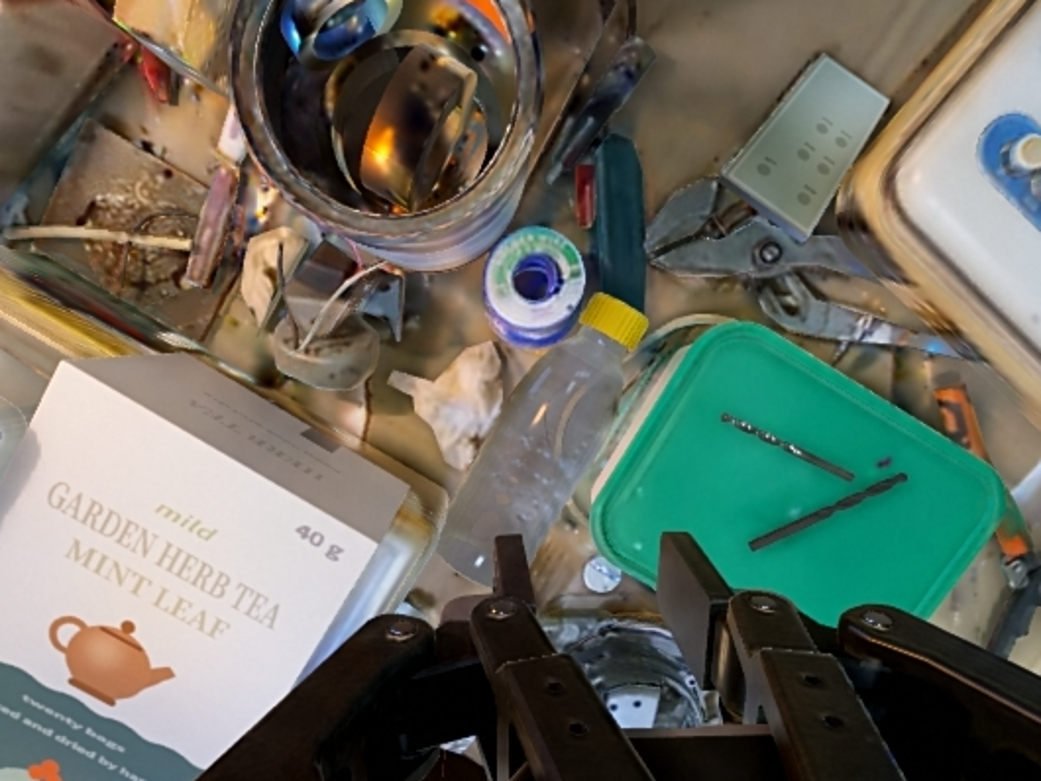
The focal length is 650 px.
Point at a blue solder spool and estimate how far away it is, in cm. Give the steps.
Location: (527, 248)
Opposite edges: (534, 225), (534, 349)
Apparent size = 349 - 225 = 124 px
Physical size ≈ 6.6 cm
Depth = focal length · physical size / apparent size = 650 · 6.6 / 124 = 34.6 cm
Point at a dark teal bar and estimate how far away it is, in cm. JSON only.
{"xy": [619, 185], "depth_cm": 33.1}
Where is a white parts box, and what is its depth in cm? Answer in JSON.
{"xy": [16, 71], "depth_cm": 28.3}
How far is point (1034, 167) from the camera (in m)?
0.282
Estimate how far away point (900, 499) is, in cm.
30.5
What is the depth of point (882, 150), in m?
0.297
